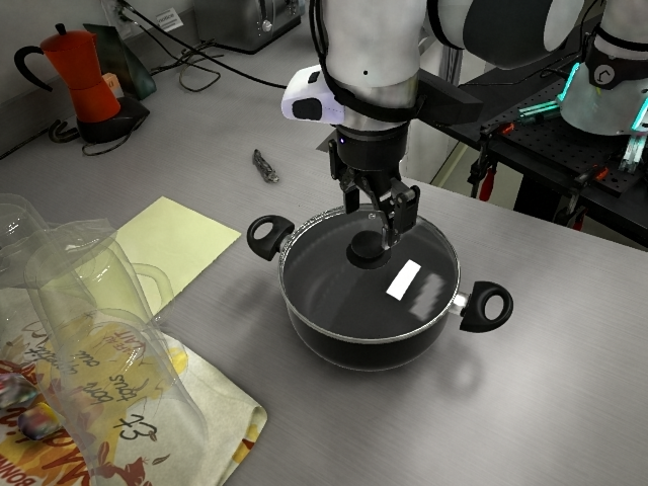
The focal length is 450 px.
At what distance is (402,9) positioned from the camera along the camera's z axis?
350mm

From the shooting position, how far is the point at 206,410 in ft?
1.957

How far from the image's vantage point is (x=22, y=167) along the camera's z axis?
1015mm

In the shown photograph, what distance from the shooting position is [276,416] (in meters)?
0.592

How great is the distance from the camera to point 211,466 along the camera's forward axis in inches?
21.46

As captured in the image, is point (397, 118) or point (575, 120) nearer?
point (397, 118)

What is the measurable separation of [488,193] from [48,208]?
95.4 cm

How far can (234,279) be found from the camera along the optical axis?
0.756 metres

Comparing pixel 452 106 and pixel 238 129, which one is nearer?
pixel 452 106

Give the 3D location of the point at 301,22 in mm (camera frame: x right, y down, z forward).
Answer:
(-75, -728, 1497)

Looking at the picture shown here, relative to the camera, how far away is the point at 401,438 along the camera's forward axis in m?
0.564

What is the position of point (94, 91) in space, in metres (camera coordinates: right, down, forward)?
(-0.508, -0.335, 1.003)

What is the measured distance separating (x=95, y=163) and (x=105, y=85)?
181 mm

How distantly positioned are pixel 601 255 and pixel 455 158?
175.0 cm

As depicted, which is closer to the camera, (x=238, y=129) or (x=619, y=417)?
(x=619, y=417)

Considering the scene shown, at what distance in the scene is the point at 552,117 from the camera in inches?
38.13

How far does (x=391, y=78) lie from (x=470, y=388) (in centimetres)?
42.1
